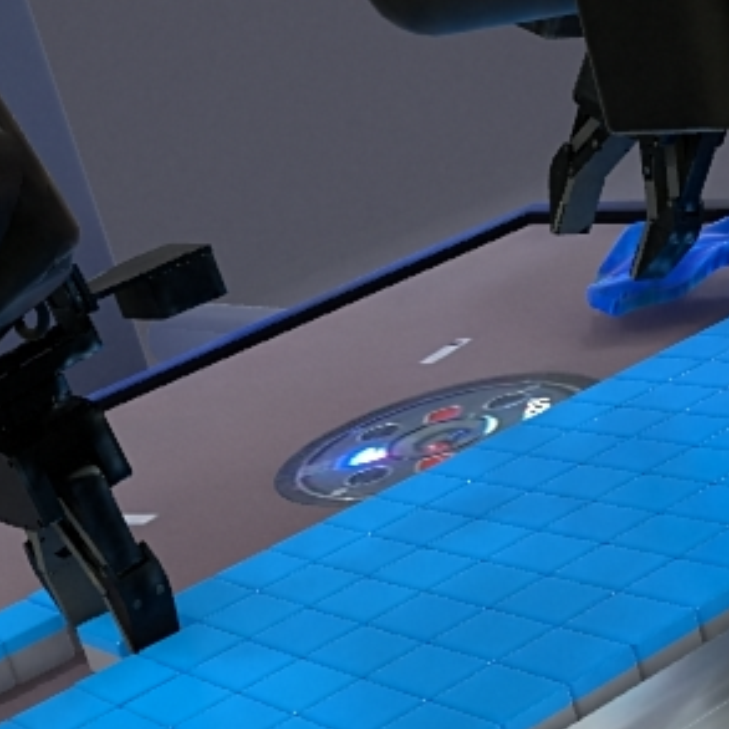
the surface at (692, 449)–the surface at (399, 563) distance:
17.0 cm
sensor-to-surface at (431, 501) distance:
109.0 cm
the surface at (692, 449) distance from lens:
104.9 cm
farther one between the surface at (553, 225) and the surface at (521, 610):
the surface at (553, 225)
